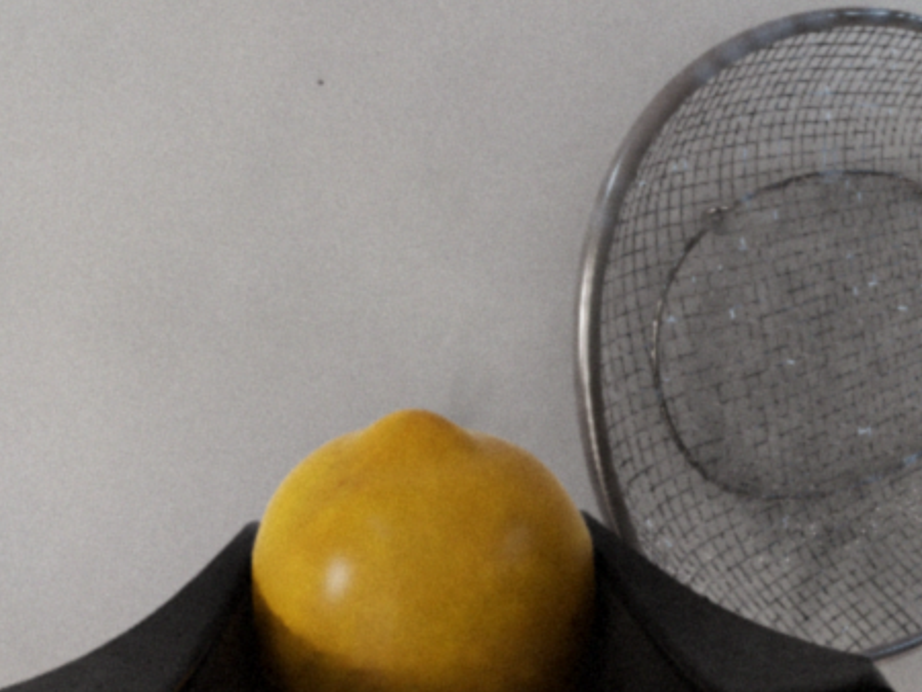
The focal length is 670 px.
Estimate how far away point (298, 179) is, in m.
0.20
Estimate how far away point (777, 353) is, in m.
0.23
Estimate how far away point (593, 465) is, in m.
0.15
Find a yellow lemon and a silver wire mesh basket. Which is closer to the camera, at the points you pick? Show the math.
Yellow lemon: pixel (404, 629), depth ≈ 8.1 cm
Silver wire mesh basket: pixel (611, 490), depth ≈ 14.9 cm
Comparison: 8.1 < 14.9
Closer: yellow lemon
